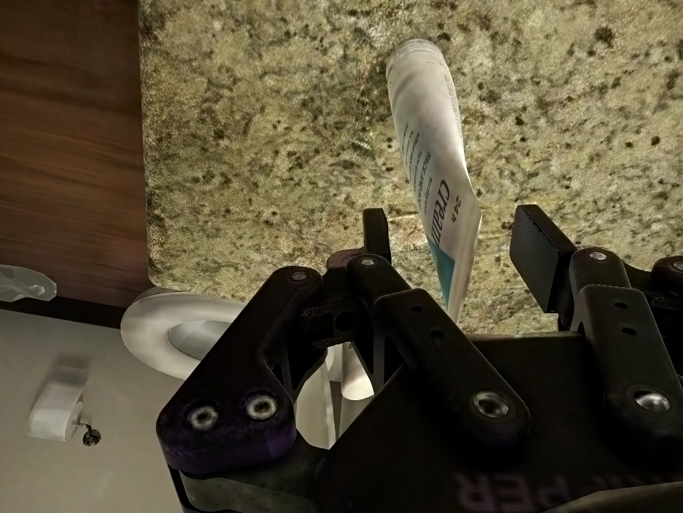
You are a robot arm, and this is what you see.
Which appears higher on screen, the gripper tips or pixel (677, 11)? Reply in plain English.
In the image, pixel (677, 11) appears higher than the gripper tips.
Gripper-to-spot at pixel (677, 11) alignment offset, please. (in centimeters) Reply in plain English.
Needs 15.7 centimetres right and 6.6 centimetres up to point at the spot at pixel (677, 11).
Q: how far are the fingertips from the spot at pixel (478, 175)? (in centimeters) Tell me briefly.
Close to 19.6 centimetres.
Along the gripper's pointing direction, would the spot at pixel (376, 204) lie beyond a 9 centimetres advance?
Yes
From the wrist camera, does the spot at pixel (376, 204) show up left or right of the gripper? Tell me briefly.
Left, I think.
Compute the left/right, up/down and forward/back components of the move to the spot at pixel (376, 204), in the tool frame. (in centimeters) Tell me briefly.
It's 1.3 centimetres left, 7.1 centimetres down and 18.8 centimetres forward.
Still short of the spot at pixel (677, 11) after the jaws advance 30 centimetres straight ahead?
No
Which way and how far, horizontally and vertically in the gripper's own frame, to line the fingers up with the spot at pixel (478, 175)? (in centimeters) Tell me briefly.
Go 6.3 centimetres right and 4.4 centimetres down.
